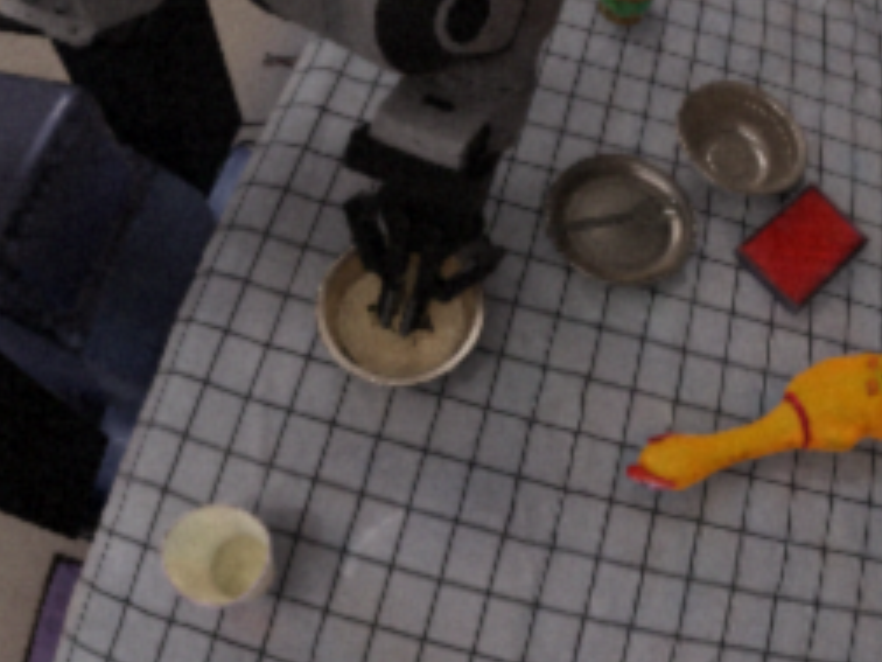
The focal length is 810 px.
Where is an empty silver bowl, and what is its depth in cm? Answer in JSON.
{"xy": [754, 148], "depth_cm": 78.4}
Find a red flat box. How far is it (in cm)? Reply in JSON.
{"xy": [806, 243], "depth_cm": 72.8}
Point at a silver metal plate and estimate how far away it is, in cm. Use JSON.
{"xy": [621, 183], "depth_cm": 75.2}
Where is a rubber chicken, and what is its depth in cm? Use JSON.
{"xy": [803, 422], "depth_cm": 62.3}
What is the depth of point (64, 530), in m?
0.839
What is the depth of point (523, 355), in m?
0.672
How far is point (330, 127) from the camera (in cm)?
74.9
